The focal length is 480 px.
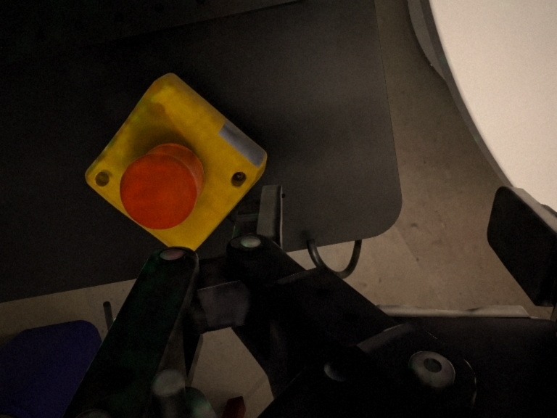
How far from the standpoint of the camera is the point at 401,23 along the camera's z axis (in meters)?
1.02

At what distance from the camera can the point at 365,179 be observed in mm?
325

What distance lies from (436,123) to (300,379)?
1.08 m

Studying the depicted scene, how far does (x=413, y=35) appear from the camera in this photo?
3.380ft

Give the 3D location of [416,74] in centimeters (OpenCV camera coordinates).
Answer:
(30.1, -29.3, 105.2)

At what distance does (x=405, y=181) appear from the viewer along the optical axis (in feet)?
3.67

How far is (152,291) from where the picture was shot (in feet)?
0.33

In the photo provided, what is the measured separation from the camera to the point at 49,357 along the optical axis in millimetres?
1061

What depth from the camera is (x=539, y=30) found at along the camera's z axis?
36.7cm

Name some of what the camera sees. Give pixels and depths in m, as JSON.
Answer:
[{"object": "emergency stop box", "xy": [199, 167], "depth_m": 0.254}]

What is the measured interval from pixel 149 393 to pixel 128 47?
0.900 feet

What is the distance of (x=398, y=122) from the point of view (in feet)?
3.55

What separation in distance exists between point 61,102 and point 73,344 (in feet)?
3.16

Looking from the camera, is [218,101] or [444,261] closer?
[218,101]

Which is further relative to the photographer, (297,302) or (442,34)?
(442,34)

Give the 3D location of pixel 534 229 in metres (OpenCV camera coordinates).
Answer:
(0.072, 0.006, 0.135)

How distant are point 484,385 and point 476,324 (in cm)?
1.6

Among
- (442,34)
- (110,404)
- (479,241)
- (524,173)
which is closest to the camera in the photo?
(110,404)
